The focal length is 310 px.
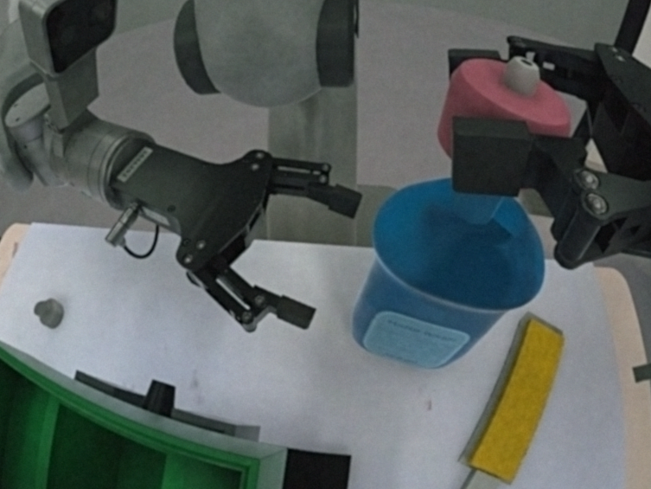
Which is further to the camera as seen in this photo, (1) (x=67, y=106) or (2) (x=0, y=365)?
(1) (x=67, y=106)

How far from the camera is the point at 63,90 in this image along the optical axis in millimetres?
107

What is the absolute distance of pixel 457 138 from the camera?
61 millimetres

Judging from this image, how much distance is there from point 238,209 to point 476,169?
13.0 centimetres

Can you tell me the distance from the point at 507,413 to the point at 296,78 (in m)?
0.311

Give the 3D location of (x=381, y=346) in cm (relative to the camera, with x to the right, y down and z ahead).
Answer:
(4.0, 7.2, 21.0)

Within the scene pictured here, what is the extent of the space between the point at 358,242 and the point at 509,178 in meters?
0.714

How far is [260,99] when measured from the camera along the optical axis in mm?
238

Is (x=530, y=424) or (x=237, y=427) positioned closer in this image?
(x=237, y=427)

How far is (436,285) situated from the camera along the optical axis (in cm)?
11.3

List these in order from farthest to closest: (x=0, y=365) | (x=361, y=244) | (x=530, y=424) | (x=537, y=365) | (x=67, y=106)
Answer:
(x=361, y=244) → (x=537, y=365) → (x=530, y=424) → (x=67, y=106) → (x=0, y=365)

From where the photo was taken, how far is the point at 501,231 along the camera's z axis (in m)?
0.102

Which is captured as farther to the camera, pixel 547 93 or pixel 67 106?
pixel 67 106

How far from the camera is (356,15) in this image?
43.4cm

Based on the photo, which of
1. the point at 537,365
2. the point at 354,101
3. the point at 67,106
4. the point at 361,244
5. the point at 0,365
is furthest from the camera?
the point at 361,244

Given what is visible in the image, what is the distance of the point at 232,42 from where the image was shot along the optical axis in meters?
0.187

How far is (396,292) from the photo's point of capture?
0.461 feet

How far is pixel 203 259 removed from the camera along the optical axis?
14.8 centimetres

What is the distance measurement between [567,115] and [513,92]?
0.056 feet

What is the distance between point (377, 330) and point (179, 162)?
0.164m

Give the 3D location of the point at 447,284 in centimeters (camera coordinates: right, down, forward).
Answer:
(4.6, 1.5, 11.1)

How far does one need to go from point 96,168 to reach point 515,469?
0.365 metres

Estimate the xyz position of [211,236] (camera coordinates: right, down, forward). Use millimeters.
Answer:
(-59, -4, 155)
